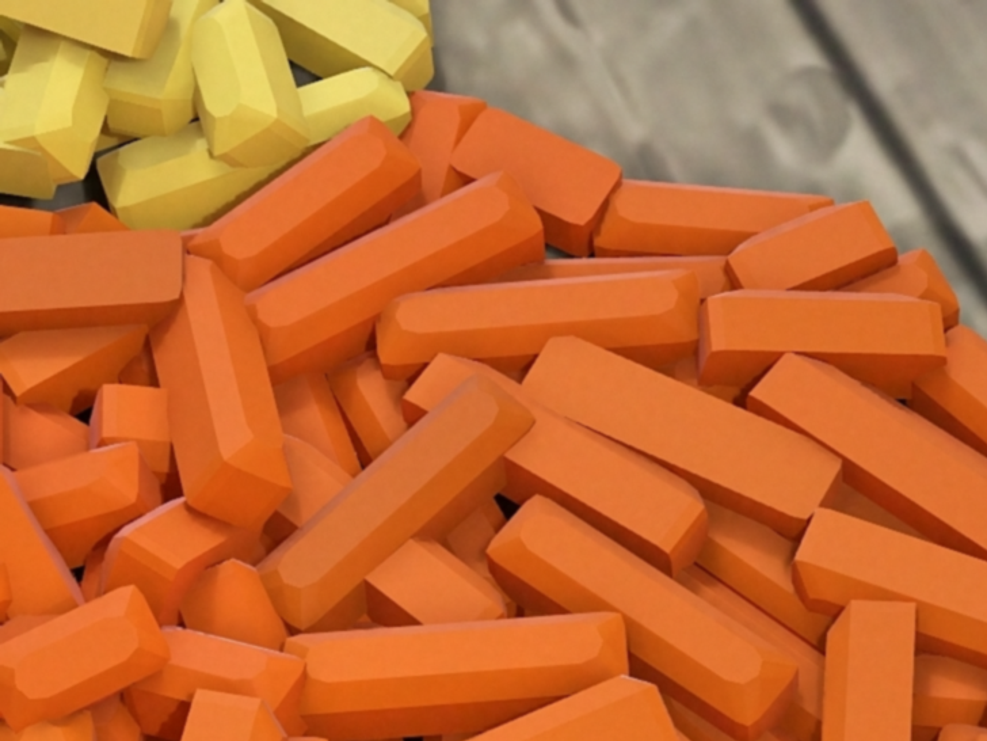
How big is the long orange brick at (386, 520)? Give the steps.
Physical span ≈ 2.8 cm
Edges: (279, 617), (520, 402)
Span in the image = √((520 - 279)² + (617 - 402)²) = 323 px
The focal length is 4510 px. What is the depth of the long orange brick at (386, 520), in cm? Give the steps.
Depth = focal length · physical span / span in the image = 4510 · 2.8 / 323 = 39.1 cm
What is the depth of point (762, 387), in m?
0.390
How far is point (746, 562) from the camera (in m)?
0.386
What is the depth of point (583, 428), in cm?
38.9
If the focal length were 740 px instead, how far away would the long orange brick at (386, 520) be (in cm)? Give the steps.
Depth = focal length · physical span / span in the image = 740 · 2.8 / 323 = 6.4 cm
